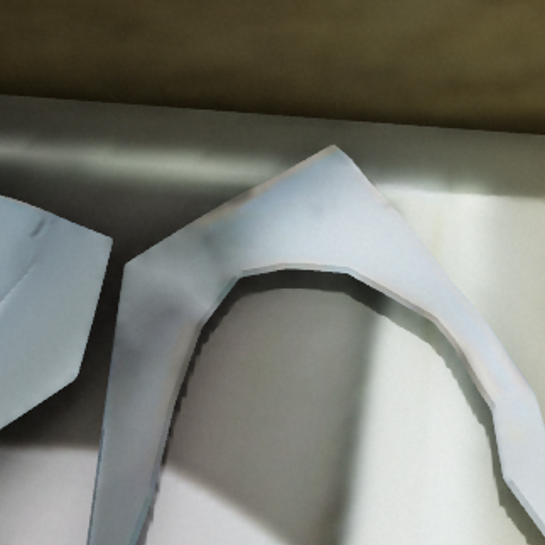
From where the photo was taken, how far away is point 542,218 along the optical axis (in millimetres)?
203

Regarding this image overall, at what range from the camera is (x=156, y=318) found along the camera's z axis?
0.189m

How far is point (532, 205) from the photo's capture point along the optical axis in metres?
0.206

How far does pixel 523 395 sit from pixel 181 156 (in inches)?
3.88

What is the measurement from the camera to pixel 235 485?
0.565ft

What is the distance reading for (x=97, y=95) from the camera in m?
0.239

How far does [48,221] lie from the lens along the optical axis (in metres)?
0.208

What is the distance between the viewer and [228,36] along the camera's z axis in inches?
8.45

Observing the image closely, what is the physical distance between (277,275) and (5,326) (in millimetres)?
56

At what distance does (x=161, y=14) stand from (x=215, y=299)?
7.1 cm

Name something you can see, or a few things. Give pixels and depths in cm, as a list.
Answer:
- curved white scrap (159, 282): 19.4 cm
- white angular scrap (7, 301): 19.4 cm

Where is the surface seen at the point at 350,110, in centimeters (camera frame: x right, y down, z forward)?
(1.9, -3.9, 22.5)

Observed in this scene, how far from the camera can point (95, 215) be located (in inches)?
8.48

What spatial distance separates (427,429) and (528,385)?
20 millimetres

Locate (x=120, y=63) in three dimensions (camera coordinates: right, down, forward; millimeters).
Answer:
(-38, -52, 228)
